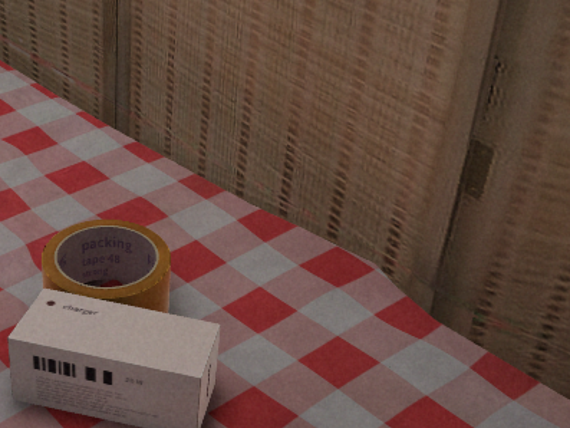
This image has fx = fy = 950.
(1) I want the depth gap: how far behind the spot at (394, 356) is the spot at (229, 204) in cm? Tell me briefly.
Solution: Roughly 15.4 cm.
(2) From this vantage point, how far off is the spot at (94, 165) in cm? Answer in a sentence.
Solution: I'd estimate 96.4 cm.
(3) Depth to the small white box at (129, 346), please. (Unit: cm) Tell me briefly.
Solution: Depth: 66.6 cm.
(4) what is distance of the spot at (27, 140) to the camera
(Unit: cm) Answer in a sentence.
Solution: Its depth is about 99.0 cm.
